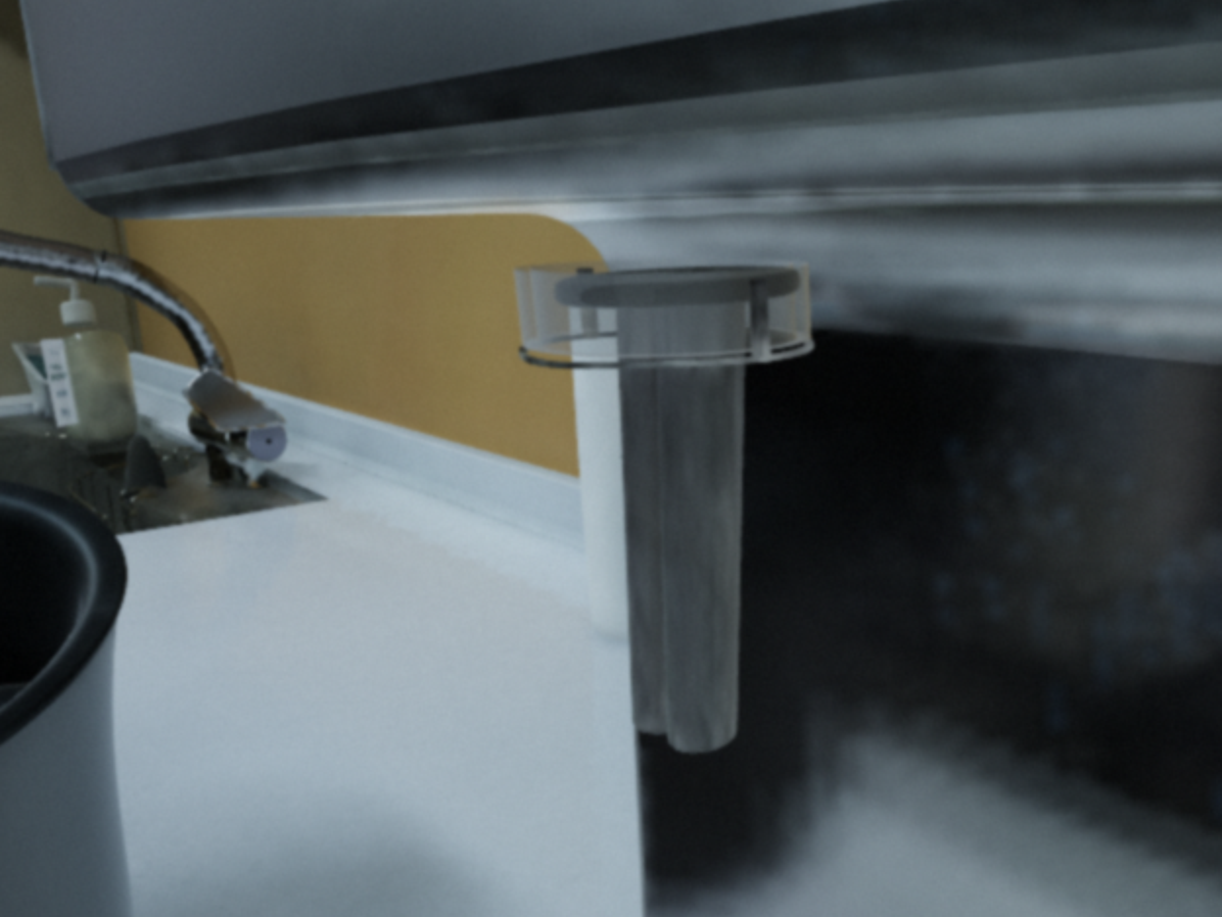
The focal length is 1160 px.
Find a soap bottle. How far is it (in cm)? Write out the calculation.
Pixel: (79, 373)
Endpoints: (81, 333), (101, 438)
Span in the image = √((101 − 81)² + (438 − 333)²) = 107 px
True span ≈ 13.0 cm
Distance = focal length × true span / span in the image = 1160 × 13.0 / 107 = 140.9 cm
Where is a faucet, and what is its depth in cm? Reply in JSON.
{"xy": [155, 289], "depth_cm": 111.1}
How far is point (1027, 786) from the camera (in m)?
0.165
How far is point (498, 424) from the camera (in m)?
1.023
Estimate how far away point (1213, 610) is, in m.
0.138
